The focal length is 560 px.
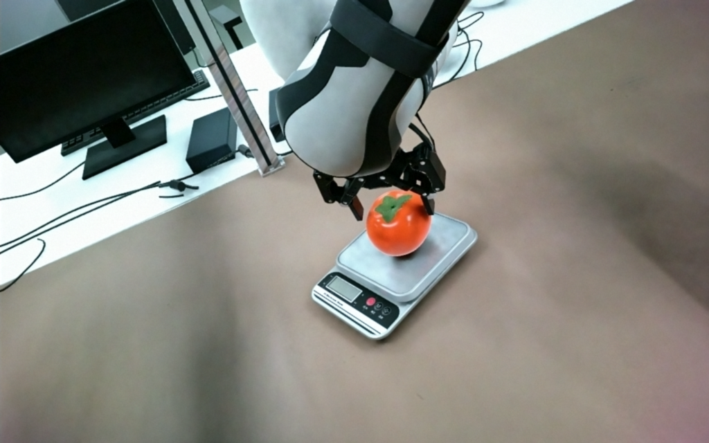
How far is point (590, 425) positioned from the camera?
53.3cm

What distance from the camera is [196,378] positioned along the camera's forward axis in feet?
2.42

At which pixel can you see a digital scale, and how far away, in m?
[381, 286], 0.704 m

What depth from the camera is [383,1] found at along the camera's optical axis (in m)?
0.30

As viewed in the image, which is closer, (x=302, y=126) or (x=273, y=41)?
(x=302, y=126)

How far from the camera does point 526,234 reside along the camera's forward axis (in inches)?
29.39

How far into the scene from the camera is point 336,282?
2.493ft

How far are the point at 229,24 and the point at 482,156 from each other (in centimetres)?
148.4

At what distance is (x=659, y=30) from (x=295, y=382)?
897mm

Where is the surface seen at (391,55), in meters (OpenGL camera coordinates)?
(0.021, 0.095, -0.322)

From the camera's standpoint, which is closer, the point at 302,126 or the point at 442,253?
the point at 302,126

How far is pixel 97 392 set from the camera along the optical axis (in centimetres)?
78.0

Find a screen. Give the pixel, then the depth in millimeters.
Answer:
[76,61], 1252 millimeters

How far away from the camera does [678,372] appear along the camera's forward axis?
54.5 cm

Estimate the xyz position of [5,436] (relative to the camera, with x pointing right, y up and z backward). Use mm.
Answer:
(-478, -295, -771)

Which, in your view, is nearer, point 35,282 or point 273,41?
point 273,41

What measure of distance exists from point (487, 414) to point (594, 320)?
162mm

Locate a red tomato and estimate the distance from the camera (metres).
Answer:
(391, 214), 0.695 metres

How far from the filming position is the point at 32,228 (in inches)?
48.68

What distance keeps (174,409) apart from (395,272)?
32.8 cm
